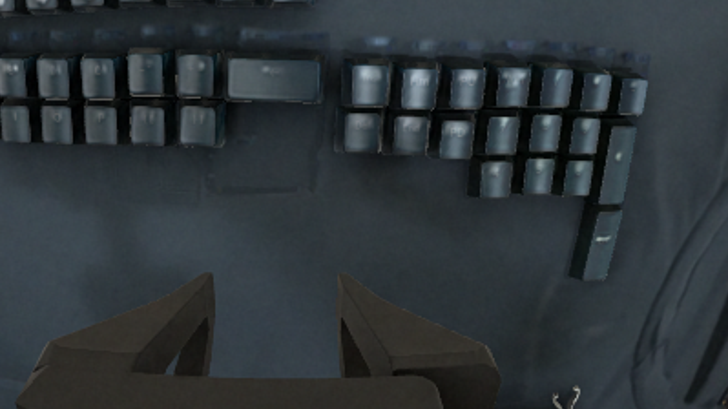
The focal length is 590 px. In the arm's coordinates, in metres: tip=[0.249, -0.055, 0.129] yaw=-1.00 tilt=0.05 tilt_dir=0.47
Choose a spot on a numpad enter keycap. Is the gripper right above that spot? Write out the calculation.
Numpad enter keycap: pixel (604, 229)
Spot straight below the gripper: (278, 208)
Error right in the picture ≈ 0.138 m
Error up in the picture ≈ -0.009 m
Picture right, in the arm's axes = (cos(yaw), sin(yaw)) = (cos(-1.00), sin(-1.00)) = (0.540, -0.841)
Picture up, in the arm's axes = (-sin(yaw), cos(yaw)) = (0.841, 0.540)
Move = error right × picture right + error up × picture up = 0.138 × (0.540, -0.841) + (-0.009) × (0.841, 0.540) = (0.067, -0.121) m
Target = tip + move = (0.249, -0.055) + (0.067, -0.121) = (0.316, -0.176) m
Length of the move = √(0.067² + (-0.121)²) = 0.138 m
Lined up (within 0.02 m)? 0.138 ≥ 0.02, so no
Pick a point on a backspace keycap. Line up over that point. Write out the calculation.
Backspace keycap: pixel (298, 75)
Spot straight below the gripper: (278, 208)
Error right in the picture ≈ 0.007 m
Error up in the picture ≈ 0.055 m
Picture right, in the arm's axes = (cos(yaw), sin(yaw)) = (cos(-1.00), sin(-1.00)) = (0.540, -0.841)
Picture up, in the arm's axes = (-sin(yaw), cos(yaw)) = (0.841, 0.540)
Move = error right × picture right + error up × picture up = 0.007 × (0.540, -0.841) + 0.055 × (0.841, 0.540) = (0.050, 0.024) m
Target = tip + move = (0.249, -0.055) + (0.050, 0.024) = (0.299, -0.031) m
Length of the move = √(0.050² + 0.024²) = 0.055 m
Already lined up (within 0.02 m)? 0.055 ≥ 0.02, so no
